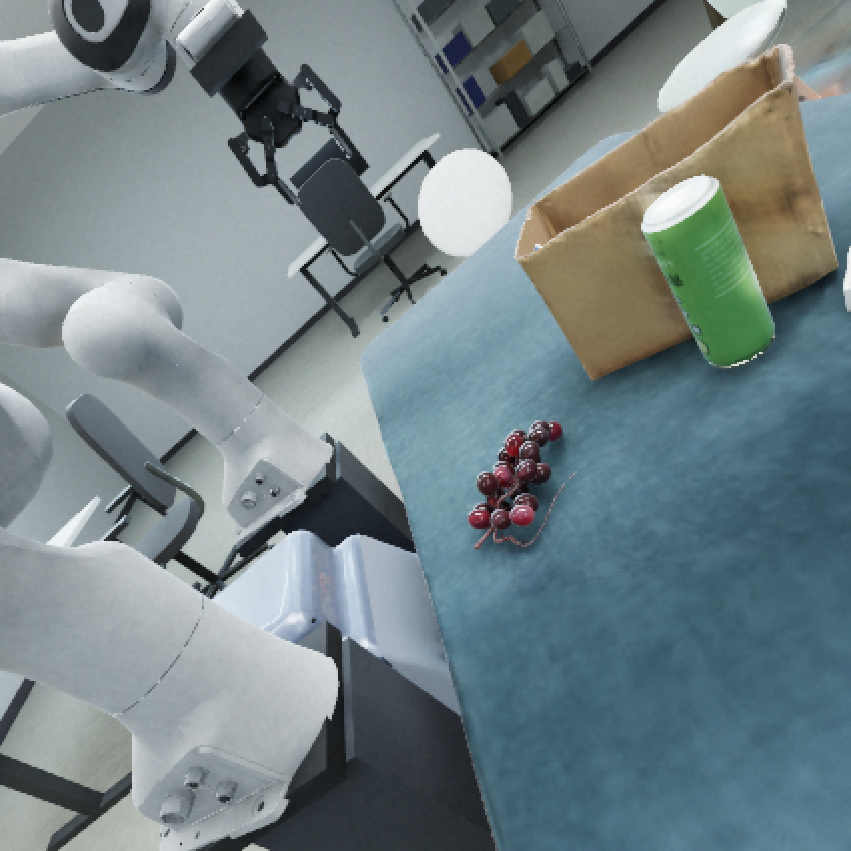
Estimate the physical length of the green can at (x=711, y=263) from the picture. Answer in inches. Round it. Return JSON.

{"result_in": 6}

